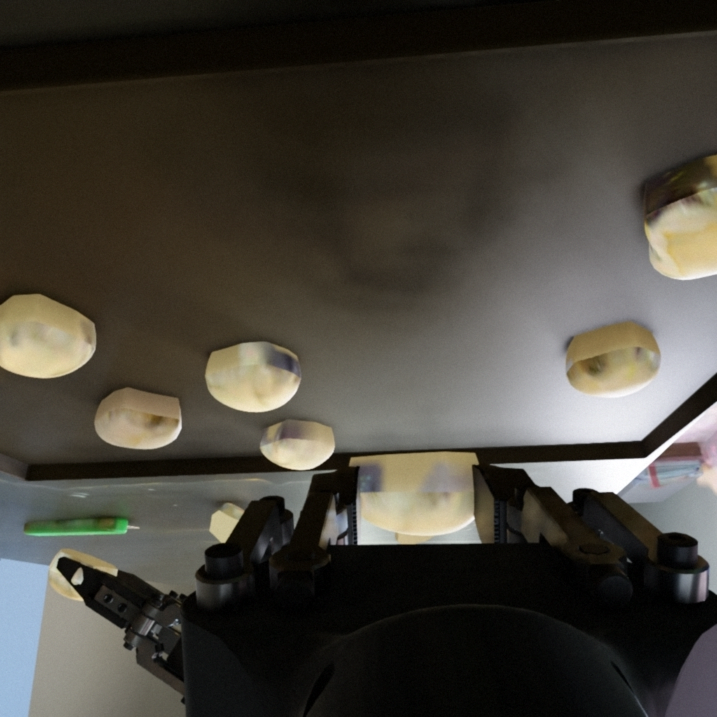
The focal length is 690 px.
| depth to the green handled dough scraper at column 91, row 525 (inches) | 30 |
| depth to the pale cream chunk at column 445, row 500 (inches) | 8 |
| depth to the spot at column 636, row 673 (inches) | 4 |
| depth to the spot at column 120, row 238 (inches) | 9 |
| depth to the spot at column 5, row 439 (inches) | 18 |
